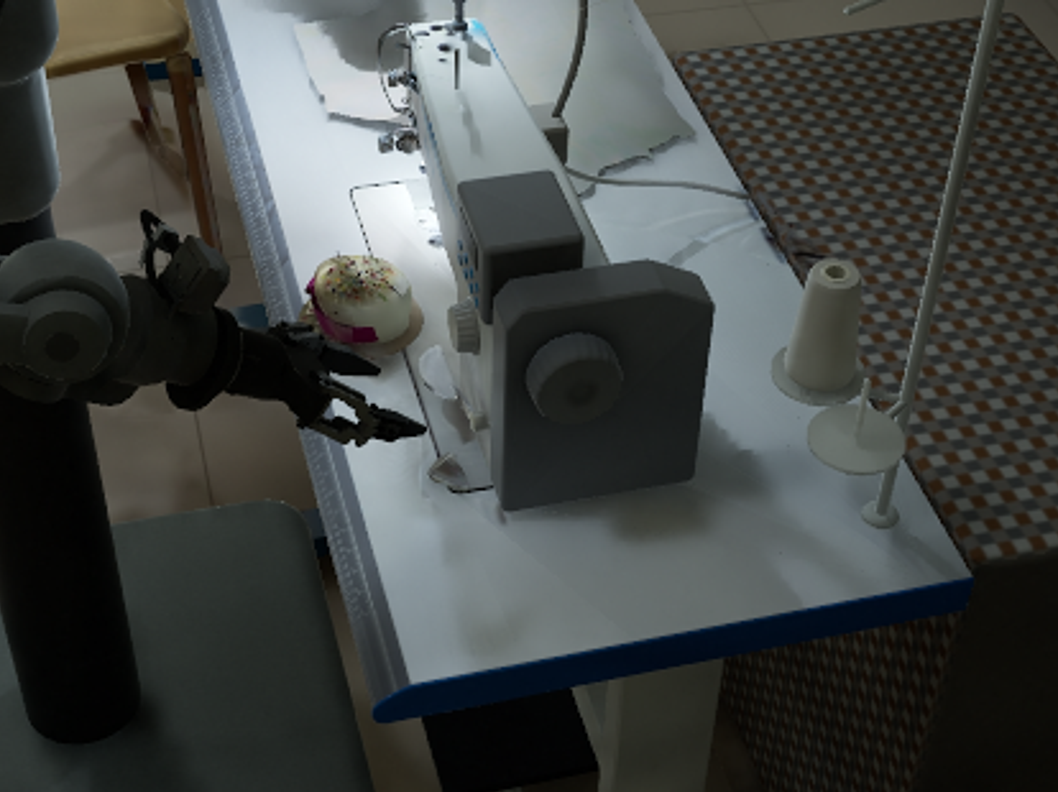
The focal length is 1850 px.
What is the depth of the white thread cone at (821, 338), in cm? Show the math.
Actual span ≈ 11.4 cm
Endpoints: (817, 390), (829, 258)
Apparent span = √((829 - 817)² + (390 - 258)²) = 133 px
Distance from the camera = focal length · actual span / apparent span = 1850 · 11.4 / 133 = 158.6 cm
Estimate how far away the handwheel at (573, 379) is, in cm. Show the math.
Actual span ≈ 7.4 cm
Endpoints: (534, 399), (615, 358)
Apparent span = √((615 - 534)² + (399 - 358)²) = 91 px
Distance from the camera = focal length · actual span / apparent span = 1850 · 7.4 / 91 = 150.4 cm
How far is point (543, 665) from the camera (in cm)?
154.2
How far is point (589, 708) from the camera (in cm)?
215.4
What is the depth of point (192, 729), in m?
2.099
